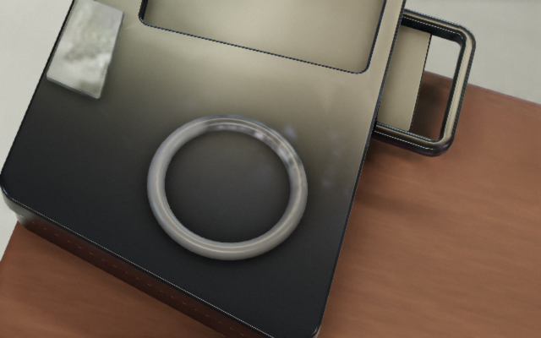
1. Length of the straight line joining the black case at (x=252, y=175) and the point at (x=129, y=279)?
8.4 cm
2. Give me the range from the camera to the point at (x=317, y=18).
82.2 cm
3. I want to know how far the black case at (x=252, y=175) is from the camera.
75.9 cm
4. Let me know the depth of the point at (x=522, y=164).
82.6 cm
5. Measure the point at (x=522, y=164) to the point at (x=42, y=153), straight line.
26.7 cm
